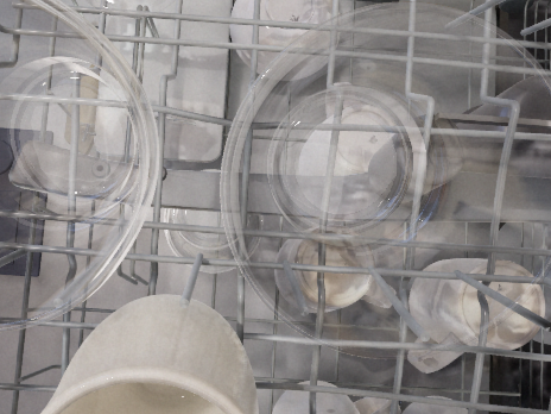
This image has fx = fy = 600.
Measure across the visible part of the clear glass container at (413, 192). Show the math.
Physical size ≈ 9.5 cm
Edge pixels: (320, 23), (477, 337)
Apparent size = √((477 − 320)² + (337 − 23)²) = 351 px
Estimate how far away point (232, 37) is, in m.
0.59
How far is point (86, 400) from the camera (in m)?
0.23
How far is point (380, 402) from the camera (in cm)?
54.3
